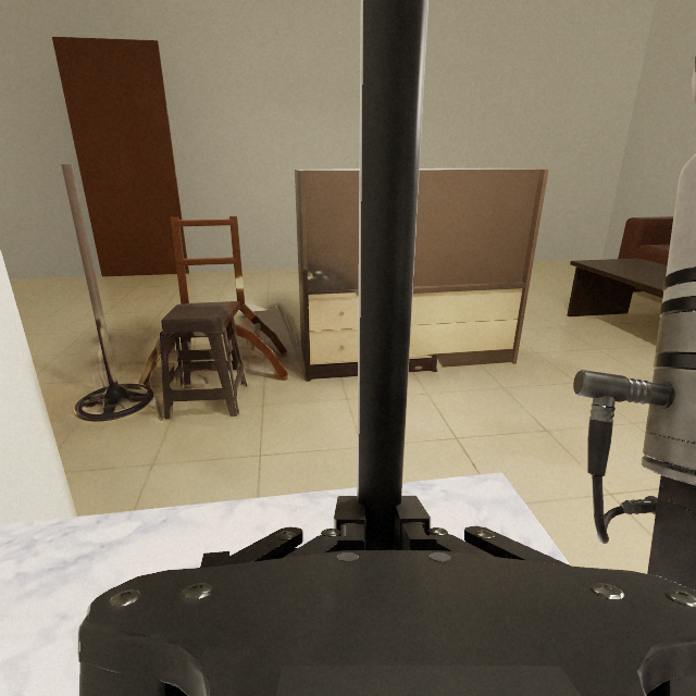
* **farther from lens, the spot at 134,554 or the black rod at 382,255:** The spot at 134,554
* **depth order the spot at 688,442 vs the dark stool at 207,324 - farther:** The dark stool at 207,324
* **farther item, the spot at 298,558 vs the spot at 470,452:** The spot at 470,452
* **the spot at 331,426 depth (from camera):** 197.7 cm
